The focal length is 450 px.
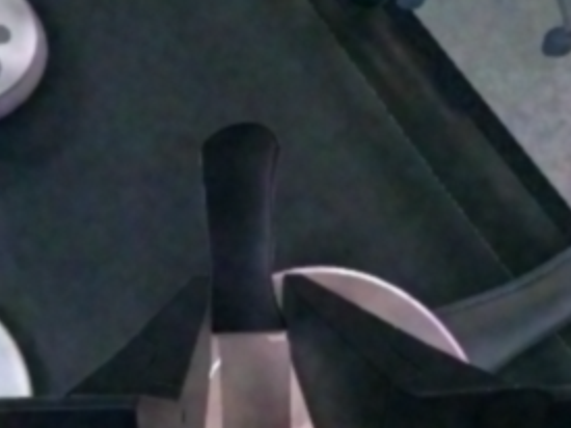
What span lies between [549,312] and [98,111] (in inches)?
7.36

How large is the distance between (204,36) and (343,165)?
0.082 meters

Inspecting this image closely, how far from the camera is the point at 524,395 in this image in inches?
1.64

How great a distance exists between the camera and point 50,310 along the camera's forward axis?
158 millimetres

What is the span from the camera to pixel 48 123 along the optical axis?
0.174 meters

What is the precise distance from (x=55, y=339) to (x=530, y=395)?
0.163 metres

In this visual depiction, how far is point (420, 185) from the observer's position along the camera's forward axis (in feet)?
0.673

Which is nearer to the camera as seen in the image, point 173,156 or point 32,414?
point 32,414

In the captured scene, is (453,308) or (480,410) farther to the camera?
(453,308)

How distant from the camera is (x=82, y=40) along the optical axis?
0.185 metres

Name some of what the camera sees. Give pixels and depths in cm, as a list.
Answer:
- toy kitchen knife (254, 408): 9.8 cm

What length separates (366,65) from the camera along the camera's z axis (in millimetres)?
214

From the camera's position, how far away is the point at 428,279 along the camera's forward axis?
198mm

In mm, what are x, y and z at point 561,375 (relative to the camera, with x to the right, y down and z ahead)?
(104, 66, 201)

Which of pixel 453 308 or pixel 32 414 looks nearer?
pixel 32 414

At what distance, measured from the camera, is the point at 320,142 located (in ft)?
0.657

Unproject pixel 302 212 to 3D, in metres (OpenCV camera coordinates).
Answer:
(0.003, 0.001, 0.191)

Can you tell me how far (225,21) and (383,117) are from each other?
0.080 meters
